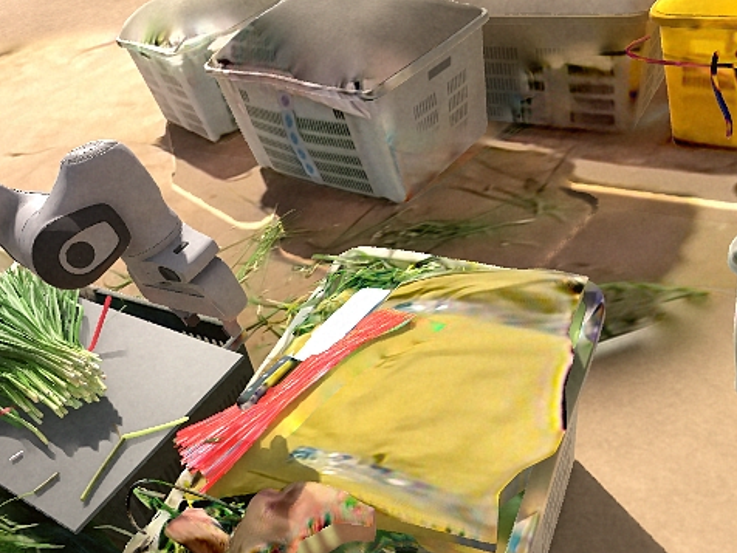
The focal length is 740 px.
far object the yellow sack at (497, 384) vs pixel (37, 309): pixel (37, 309)
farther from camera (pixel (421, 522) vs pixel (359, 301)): pixel (359, 301)
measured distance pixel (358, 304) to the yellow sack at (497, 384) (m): 0.297
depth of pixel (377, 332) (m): 1.045
